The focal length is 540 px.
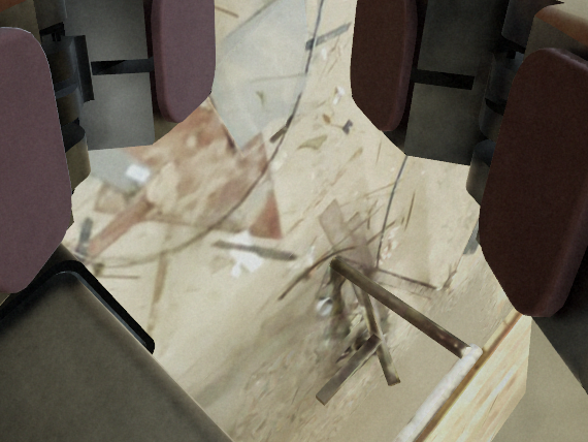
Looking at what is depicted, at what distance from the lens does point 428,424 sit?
164.1 cm

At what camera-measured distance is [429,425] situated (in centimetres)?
163.8

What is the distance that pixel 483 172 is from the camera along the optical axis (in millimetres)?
97

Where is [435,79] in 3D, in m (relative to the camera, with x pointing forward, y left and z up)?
(0.108, -0.028, 0.028)

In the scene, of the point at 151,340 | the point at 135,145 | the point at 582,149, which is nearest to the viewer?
the point at 582,149

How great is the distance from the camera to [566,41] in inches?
2.47

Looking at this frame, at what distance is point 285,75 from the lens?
1.522 metres

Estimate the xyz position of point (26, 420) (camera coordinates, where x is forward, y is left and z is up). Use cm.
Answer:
(29.2, 14.6, -10.9)

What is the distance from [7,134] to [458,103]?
0.079 meters

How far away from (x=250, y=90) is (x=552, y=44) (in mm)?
1433

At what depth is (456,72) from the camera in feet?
0.335

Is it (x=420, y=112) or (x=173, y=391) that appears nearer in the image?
(x=420, y=112)

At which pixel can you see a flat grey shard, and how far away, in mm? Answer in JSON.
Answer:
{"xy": [258, 75], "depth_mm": 1451}

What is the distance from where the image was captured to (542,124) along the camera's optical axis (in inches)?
2.48

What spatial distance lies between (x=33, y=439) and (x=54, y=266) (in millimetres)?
111

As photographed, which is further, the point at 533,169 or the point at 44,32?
the point at 44,32

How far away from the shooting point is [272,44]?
1442mm

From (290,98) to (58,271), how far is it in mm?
1288
